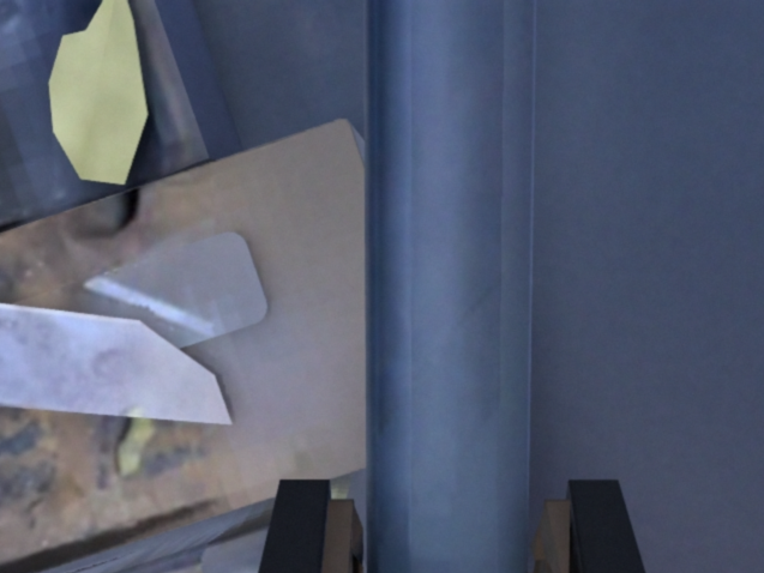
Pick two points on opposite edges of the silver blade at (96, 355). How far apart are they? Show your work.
True size ≈ 1.6 cm
Endpoints: (92, 413), (100, 315)
Size in the image = sqrt((100 - 92)^2 + (413 - 315)^2) = 98 px
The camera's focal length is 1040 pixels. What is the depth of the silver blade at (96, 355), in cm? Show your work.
Distance = focal length * true size / size in the image = 1040 * 1.6 / 98 = 17.0 cm
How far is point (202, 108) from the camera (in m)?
0.179
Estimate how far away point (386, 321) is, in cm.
8.4
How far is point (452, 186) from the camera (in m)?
0.080
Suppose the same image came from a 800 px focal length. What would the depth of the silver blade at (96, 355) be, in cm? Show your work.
Distance = focal length * true size / size in the image = 800 * 1.6 / 98 = 13.1 cm
